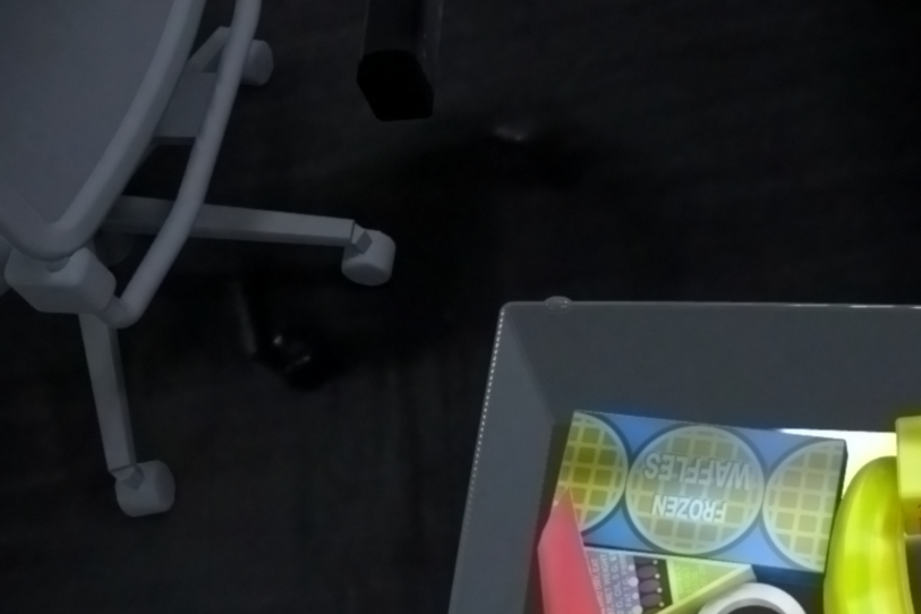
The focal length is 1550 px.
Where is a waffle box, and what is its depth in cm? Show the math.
Position in the image: (666, 462)
Edges: (689, 557), (707, 423)
Size in pixels = sqrt((707 - 689)^2 + (557 - 423)^2) = 135 px
Actual size ≈ 6.8 cm
Distance from the camera = focal length * actual size / size in pixels = 1550 * 6.8 / 135 = 78.1 cm
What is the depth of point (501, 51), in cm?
201.3
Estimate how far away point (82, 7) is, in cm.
134.1
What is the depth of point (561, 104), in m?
1.96
